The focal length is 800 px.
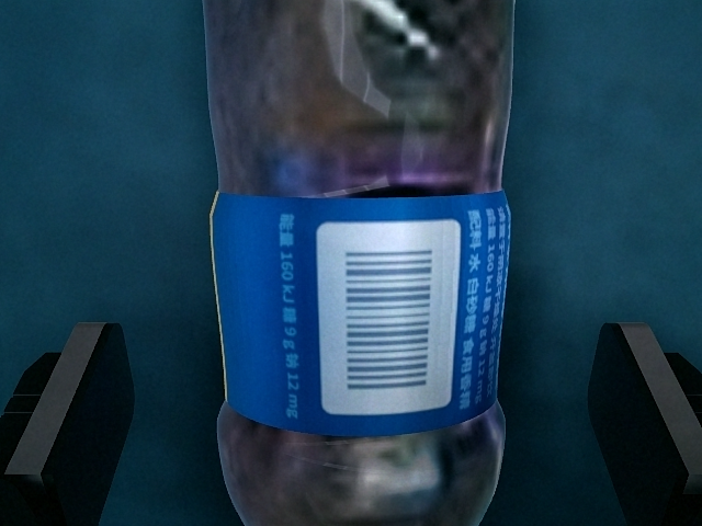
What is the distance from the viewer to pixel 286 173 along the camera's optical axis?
13.1 centimetres

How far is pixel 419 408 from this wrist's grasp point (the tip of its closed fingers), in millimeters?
21

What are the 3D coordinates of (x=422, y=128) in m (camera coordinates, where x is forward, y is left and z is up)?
(0.128, -0.012, 0.022)

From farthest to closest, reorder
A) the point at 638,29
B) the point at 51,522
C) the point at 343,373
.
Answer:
the point at 638,29 → the point at 343,373 → the point at 51,522

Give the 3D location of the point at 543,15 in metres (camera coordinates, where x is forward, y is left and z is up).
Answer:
(0.181, -0.044, 0.056)

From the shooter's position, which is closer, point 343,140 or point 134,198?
point 343,140

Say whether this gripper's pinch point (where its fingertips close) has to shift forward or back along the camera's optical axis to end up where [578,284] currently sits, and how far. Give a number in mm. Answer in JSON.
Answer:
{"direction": "forward", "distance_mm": 38}

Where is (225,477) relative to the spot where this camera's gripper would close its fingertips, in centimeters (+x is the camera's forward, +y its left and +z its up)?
(0.2, 2.6, -2.6)

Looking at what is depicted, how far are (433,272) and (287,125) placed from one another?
0.111ft

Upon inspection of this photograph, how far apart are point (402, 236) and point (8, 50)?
0.360 feet

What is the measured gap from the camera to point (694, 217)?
18.7 cm

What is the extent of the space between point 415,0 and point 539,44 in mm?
65

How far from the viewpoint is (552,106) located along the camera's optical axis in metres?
0.183

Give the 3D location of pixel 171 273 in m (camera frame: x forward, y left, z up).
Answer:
(0.188, 0.042, -0.002)

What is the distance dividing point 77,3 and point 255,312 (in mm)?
91

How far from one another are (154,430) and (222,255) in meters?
0.070

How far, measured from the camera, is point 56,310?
190 mm

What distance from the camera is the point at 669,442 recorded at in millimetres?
114

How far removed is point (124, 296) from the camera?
0.189 meters

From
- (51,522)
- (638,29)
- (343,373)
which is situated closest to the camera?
(51,522)

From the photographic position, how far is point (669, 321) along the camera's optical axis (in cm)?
19.1

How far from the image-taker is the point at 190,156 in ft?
0.606

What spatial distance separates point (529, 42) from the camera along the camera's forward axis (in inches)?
7.14

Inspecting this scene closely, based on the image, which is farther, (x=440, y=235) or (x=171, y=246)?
(x=171, y=246)

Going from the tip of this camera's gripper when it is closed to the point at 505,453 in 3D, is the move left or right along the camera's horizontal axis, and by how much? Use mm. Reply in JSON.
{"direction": "right", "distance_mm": 36}

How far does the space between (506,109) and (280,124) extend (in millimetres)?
41
